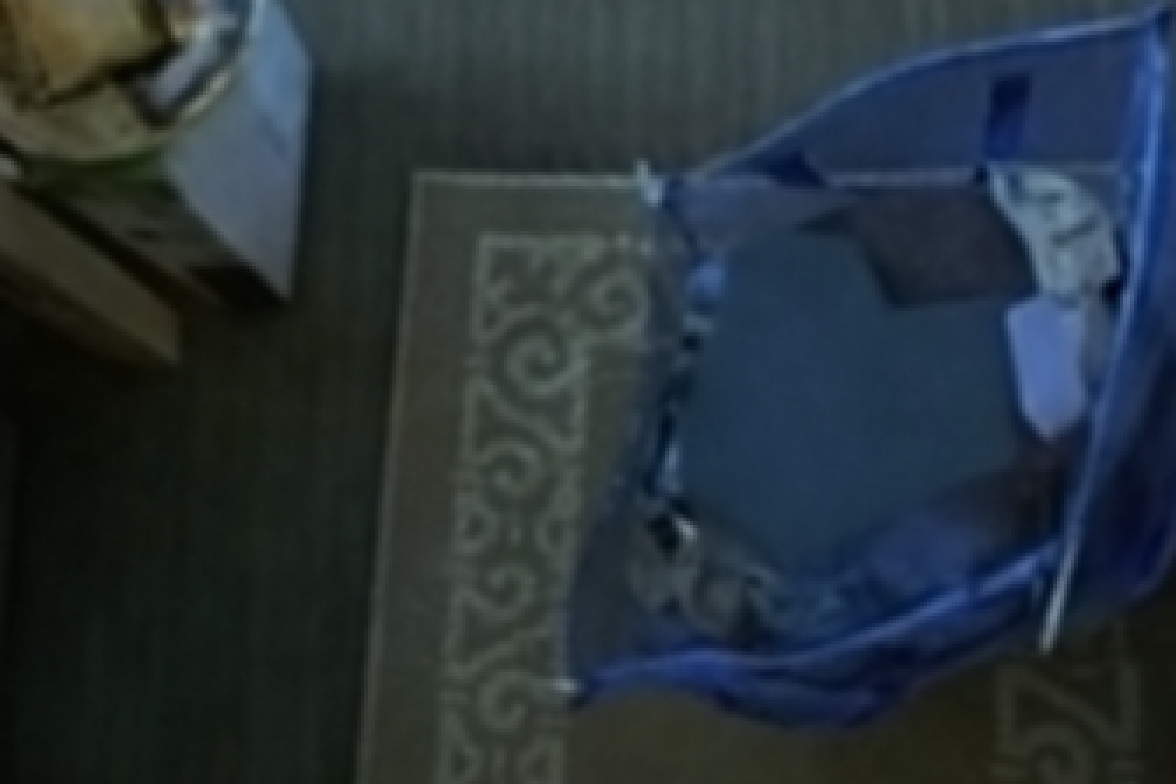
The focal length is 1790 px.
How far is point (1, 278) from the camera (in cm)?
143.0
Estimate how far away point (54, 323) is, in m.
1.59
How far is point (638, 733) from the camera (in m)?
1.61
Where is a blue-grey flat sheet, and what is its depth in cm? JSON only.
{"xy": [796, 348], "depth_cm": 118.3}
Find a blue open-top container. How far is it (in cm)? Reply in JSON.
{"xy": [866, 134], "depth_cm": 114.5}
